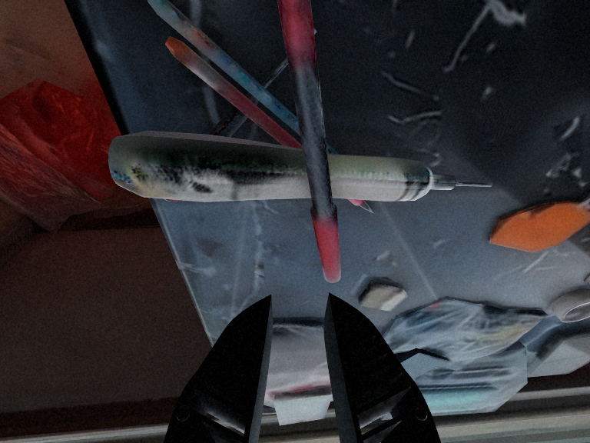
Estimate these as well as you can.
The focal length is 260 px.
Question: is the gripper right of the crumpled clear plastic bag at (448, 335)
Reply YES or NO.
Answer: NO

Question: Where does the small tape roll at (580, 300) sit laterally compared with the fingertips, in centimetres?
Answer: 30.5 centimetres to the right

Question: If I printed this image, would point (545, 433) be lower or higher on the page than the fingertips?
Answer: lower

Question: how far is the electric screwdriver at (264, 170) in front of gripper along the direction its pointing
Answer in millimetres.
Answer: 50 millimetres

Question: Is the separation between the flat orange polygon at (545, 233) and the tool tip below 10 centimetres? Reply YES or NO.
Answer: NO

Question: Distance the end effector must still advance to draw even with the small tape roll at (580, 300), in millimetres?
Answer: 99 millimetres

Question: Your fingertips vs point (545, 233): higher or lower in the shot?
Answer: lower

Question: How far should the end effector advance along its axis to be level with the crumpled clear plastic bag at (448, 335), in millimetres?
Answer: 86 millimetres

